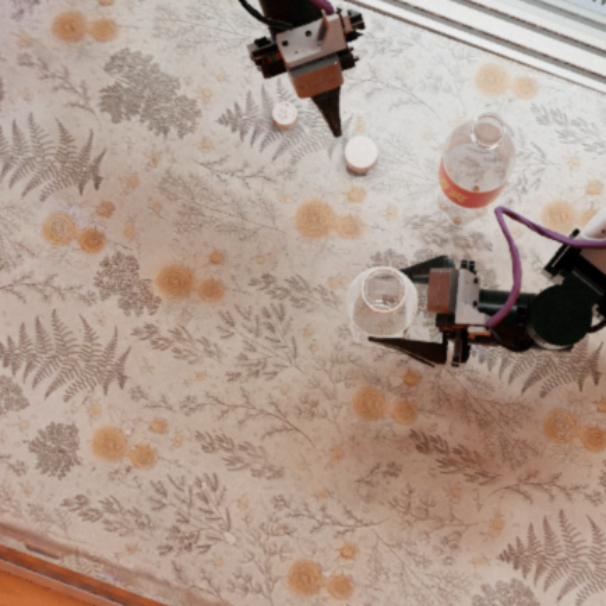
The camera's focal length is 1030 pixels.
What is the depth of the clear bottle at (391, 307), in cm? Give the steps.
Actual size ≈ 6.8 cm
Edge pixels: (346, 307), (417, 307)
Apparent size = 417 - 346 = 71 px
Depth = focal length * actual size / apparent size = 1030 * 6.8 / 71 = 98.6 cm
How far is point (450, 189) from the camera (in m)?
1.035
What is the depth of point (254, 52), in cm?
88.5
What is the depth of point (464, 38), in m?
1.197
